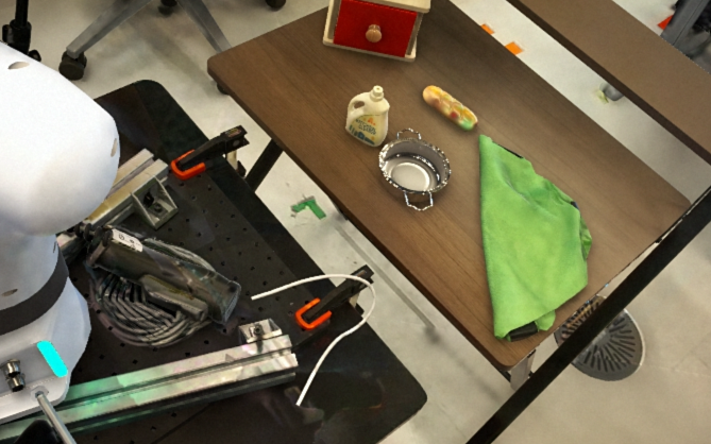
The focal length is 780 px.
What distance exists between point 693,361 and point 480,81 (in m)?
1.028

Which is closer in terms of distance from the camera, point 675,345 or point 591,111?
point 675,345

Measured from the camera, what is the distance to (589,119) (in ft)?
4.081

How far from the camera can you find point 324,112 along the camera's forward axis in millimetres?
1151

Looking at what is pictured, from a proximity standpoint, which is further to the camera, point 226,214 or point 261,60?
point 261,60

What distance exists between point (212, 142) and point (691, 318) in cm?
141.5

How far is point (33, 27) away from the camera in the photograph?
2119mm

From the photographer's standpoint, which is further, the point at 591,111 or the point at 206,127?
the point at 591,111

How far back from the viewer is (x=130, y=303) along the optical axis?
88.6 cm

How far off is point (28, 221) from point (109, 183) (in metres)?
0.058

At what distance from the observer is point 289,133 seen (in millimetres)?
1115

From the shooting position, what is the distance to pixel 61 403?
783 mm

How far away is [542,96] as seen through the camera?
1256mm

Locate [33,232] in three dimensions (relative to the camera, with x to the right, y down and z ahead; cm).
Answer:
(-20.5, 0.6, 50.5)

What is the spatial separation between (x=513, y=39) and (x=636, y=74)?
4.464 ft

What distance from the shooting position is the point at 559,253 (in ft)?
3.501

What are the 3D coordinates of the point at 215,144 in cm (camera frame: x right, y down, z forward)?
(-18.1, -10.0, 101.8)
